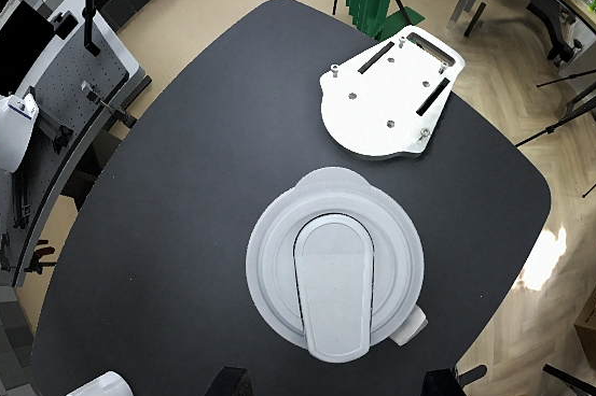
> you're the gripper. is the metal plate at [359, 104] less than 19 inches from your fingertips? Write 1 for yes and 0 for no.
1
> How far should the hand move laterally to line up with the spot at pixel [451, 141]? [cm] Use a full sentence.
The lateral move that lines the hand up with the spot at pixel [451, 141] is 18.0 centimetres right.
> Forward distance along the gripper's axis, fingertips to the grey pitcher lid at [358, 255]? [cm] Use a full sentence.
The fingertips would draw level with the grey pitcher lid at [358, 255] after a forward move of 5.0 centimetres.
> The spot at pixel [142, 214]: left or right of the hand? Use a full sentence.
Measured against the claw, the spot at pixel [142, 214] lies left.
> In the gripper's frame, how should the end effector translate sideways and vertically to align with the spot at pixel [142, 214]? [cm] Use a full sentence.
The in-plane displacement from the gripper axis to the spot at pixel [142, 214] amounts to 31.9 centimetres left and 2.6 centimetres up.
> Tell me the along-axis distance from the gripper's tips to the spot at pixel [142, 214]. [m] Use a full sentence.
The remaining forward travel before the fingers are even with the spot at pixel [142, 214] is 0.296 metres.
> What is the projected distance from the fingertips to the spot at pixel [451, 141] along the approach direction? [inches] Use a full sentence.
For the fingertips to be even with the spot at pixel [451, 141], the arm must advance 12.4 inches.
